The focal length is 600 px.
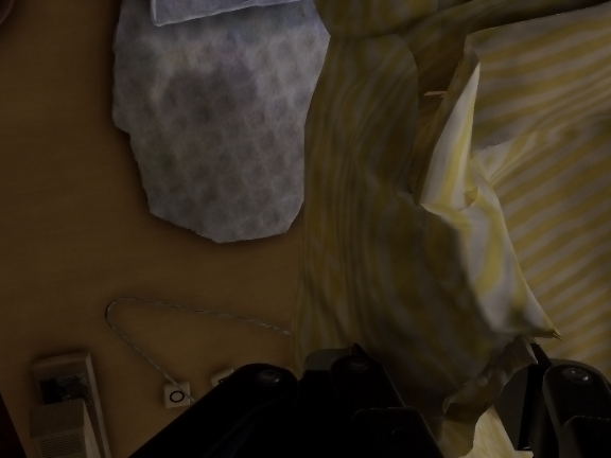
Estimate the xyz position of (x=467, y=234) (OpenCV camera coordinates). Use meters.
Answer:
(0.029, 0.001, 0.105)

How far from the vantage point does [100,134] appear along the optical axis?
376 mm

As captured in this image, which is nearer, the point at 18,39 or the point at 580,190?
the point at 580,190

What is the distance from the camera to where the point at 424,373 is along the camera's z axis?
125 millimetres

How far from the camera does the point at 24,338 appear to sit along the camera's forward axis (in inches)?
15.99

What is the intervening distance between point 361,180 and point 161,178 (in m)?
0.269

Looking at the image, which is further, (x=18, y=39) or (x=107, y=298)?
(x=107, y=298)

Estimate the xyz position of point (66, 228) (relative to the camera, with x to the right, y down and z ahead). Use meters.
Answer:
(-0.156, 0.000, 0.389)

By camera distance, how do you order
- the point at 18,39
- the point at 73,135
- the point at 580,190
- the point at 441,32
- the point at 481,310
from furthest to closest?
the point at 73,135 > the point at 18,39 > the point at 580,190 > the point at 441,32 > the point at 481,310

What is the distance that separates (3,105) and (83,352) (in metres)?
0.174

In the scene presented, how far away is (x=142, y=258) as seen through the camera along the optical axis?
410 mm

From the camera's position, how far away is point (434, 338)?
115mm

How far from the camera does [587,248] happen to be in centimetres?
20.1

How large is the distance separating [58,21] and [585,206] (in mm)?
304

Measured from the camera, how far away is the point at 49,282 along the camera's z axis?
0.398 m

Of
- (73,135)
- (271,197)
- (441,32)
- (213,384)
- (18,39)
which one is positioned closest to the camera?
(441,32)

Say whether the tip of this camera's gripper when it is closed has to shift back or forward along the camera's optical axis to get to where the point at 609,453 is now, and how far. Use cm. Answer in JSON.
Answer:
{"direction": "back", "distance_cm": 7.9}

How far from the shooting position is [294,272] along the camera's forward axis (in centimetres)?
44.7

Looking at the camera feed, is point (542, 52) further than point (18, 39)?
No

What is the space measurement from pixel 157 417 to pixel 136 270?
4.83 inches

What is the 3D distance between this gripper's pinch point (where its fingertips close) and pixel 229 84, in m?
0.255

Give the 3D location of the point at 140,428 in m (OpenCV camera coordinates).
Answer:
(-0.126, 0.152, 0.455)

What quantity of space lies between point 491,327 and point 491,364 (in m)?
0.015

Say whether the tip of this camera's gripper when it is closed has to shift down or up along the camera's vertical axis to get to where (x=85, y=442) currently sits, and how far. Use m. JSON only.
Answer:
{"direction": "down", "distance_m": 0.106}

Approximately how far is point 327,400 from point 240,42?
0.299 m

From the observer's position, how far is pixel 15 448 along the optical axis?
1242mm

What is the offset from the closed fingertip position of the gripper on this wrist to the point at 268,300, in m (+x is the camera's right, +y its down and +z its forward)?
(-0.062, 0.024, 0.279)
